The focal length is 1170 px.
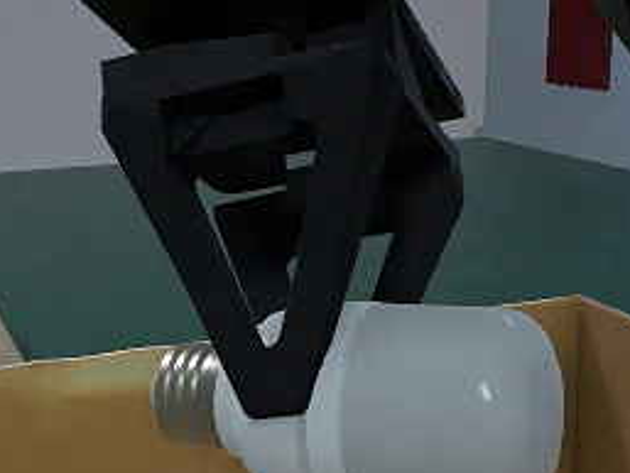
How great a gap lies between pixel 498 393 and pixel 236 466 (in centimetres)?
25.2

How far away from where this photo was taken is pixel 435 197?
30.7cm

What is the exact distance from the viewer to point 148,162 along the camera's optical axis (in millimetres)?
262

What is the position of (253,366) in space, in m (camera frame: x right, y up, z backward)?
(-0.013, -0.028, -0.253)

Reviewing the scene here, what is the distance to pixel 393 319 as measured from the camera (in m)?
0.256

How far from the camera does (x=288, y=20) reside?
0.283m

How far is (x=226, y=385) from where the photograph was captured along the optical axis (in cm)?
26.8

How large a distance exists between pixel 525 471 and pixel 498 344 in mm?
27

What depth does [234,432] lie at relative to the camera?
264 mm

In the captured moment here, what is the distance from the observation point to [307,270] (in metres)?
0.251

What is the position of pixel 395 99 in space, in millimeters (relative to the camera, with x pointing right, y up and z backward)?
(17, 30, -258)

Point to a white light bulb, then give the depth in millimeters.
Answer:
[444,435], 239 millimeters

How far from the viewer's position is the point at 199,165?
27.1cm
